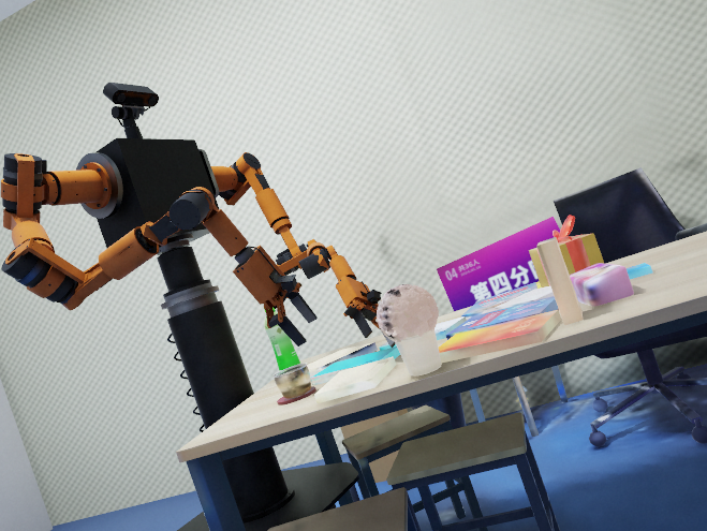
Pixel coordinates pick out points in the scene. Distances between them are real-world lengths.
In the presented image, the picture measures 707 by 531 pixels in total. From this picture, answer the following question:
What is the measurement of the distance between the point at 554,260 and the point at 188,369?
3.299ft

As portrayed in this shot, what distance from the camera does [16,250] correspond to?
102.6cm

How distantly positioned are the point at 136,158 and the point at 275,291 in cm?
68.3

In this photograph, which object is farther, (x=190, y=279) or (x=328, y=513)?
(x=190, y=279)

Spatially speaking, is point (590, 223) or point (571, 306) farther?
point (590, 223)

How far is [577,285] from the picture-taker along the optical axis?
123.1cm

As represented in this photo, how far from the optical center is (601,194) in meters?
2.533

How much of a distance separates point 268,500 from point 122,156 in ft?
3.226

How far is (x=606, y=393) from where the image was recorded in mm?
2454

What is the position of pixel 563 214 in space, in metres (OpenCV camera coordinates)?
(0.930, -0.228, 2.587)

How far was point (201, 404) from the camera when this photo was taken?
158.6 centimetres

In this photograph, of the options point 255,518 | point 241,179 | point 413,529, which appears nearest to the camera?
point 413,529

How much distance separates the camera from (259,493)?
1.566 metres

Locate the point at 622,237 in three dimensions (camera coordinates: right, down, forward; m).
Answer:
(1.138, -0.118, 2.470)

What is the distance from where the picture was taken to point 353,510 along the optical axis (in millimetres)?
1290

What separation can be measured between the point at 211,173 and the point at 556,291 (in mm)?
1089

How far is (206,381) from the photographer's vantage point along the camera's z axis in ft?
5.140
